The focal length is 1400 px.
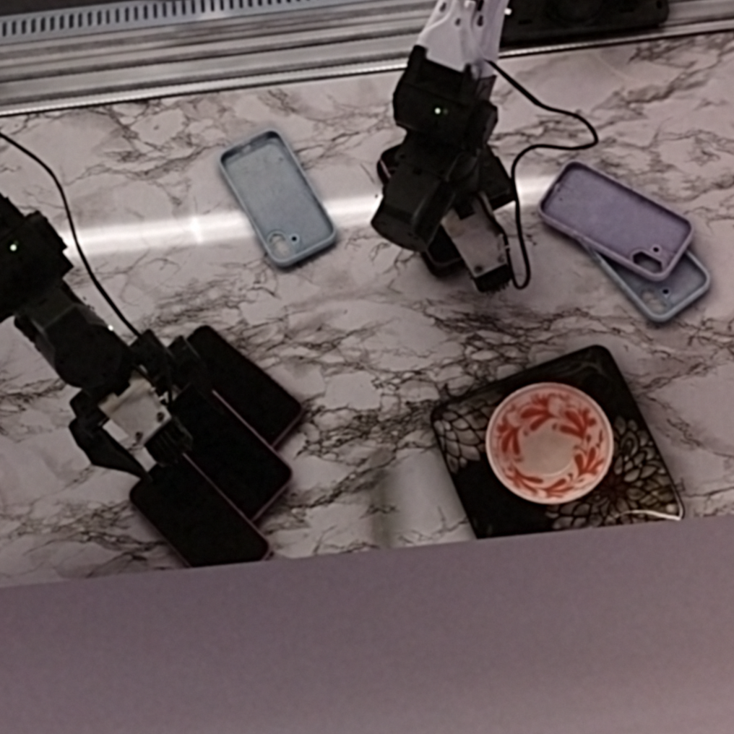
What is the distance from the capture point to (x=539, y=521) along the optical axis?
134.2 centimetres

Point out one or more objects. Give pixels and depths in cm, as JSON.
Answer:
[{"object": "lavender phone case", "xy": [601, 225], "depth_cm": 143.7}, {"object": "light blue phone case", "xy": [278, 173], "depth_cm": 149.9}]

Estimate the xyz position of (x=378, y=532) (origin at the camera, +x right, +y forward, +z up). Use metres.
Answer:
(0.012, 1.361, -0.160)

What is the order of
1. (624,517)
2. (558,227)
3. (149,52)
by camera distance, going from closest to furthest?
1. (624,517)
2. (558,227)
3. (149,52)

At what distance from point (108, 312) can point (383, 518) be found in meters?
0.364

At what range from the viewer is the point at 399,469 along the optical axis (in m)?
1.381

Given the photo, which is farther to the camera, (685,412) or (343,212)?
(343,212)

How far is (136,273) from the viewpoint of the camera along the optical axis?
1475 millimetres

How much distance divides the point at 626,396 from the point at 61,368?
0.549m

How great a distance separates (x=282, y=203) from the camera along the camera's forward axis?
1486 millimetres

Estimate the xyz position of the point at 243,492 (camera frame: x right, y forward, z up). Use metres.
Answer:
(-0.120, 1.370, -0.122)

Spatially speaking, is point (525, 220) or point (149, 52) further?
point (149, 52)

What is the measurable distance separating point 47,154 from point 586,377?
2.075 ft

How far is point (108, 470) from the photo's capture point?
140.4cm

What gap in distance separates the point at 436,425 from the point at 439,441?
0.052 ft

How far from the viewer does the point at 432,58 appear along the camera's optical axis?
3.836ft

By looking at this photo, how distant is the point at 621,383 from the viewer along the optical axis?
1.368 m

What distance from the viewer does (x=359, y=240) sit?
1469 mm
